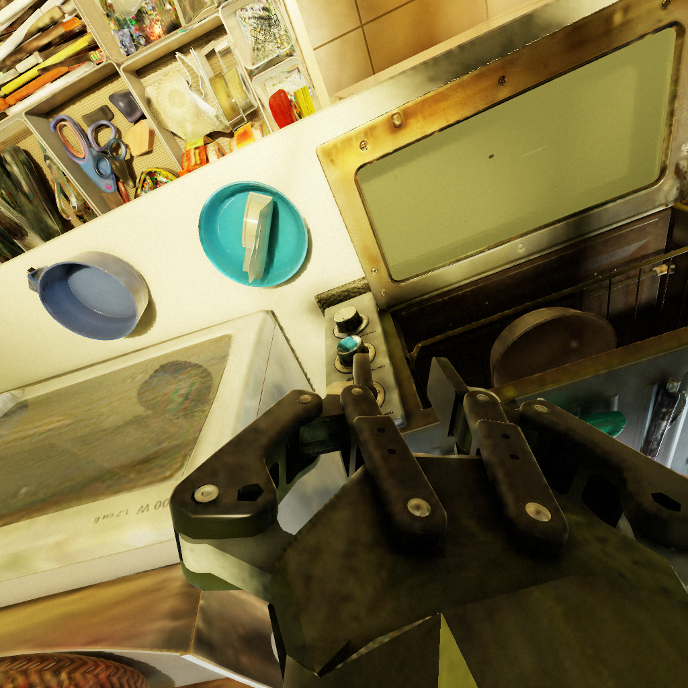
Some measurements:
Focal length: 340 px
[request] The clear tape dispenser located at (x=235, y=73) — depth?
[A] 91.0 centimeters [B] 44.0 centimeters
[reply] B
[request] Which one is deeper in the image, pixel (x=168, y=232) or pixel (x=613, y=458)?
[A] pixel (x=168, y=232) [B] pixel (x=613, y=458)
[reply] A
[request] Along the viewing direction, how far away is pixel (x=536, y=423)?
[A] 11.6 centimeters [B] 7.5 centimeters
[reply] A
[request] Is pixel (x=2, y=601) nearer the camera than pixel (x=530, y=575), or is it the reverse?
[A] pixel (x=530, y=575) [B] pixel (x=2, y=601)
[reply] A
